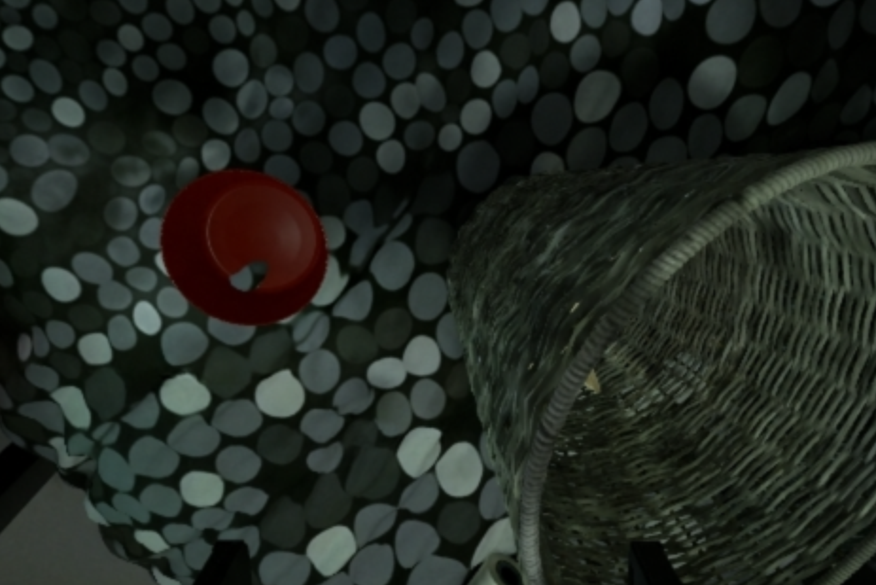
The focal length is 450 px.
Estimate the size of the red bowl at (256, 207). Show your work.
True span ≈ 12.1 cm
Edge pixels: (184, 187), (304, 307)
Apparent span = sqrt((304 - 184)^2 + (307 - 187)^2) = 170 px
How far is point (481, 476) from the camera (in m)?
0.478
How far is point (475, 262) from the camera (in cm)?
33.4
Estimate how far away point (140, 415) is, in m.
0.406
